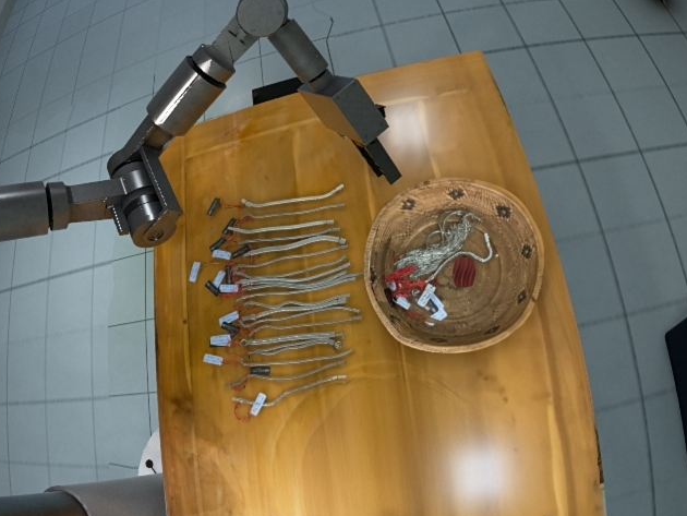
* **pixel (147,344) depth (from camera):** 168.8 cm
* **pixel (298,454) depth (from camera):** 72.5 cm
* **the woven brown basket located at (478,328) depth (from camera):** 72.5 cm
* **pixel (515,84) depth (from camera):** 173.3 cm
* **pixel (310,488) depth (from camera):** 70.3 cm
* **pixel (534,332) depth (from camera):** 71.5 cm
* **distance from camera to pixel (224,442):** 75.3 cm
